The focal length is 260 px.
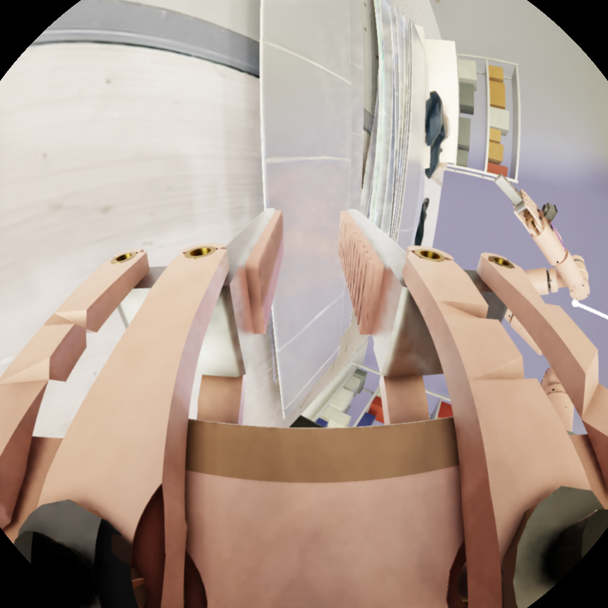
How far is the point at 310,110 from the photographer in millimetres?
119

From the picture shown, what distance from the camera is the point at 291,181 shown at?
128 mm

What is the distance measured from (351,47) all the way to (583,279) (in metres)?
0.635

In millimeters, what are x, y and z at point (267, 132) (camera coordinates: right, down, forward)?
(-17, -79, 102)

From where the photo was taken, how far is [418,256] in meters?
0.043

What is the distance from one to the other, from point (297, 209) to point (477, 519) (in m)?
0.147

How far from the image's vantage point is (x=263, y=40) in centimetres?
7.4

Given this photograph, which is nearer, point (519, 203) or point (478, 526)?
point (478, 526)

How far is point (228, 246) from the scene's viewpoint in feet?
0.199

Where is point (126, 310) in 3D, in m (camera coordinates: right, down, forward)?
(-0.036, 0.001, 0.045)

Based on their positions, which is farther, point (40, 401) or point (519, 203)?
point (519, 203)

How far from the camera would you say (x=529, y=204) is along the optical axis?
0.323 meters

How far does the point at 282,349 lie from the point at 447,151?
0.530m

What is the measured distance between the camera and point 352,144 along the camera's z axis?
174 millimetres

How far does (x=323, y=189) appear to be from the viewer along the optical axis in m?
0.156

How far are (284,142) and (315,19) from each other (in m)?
0.095

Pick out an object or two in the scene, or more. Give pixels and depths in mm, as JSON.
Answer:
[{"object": "thin rectangular sheet", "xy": [395, 52], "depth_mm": 168}, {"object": "grey sheet", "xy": [416, 82], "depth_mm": 214}]

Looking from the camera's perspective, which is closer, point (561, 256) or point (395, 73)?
point (395, 73)
